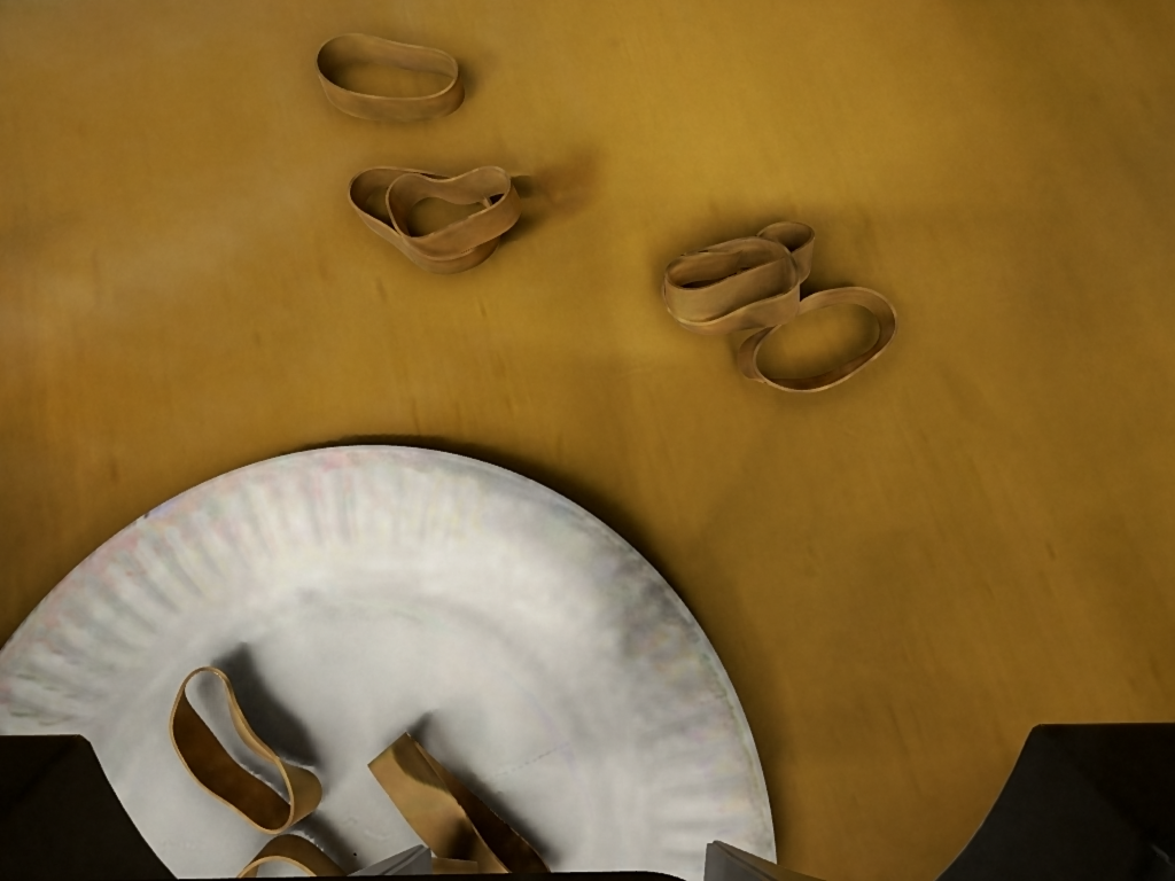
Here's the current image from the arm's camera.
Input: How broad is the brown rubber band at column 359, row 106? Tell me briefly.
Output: roughly 27 mm
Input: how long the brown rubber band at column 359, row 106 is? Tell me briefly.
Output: Around 53 mm long.
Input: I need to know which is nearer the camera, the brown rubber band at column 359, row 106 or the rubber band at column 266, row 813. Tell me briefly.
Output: Closer: the rubber band
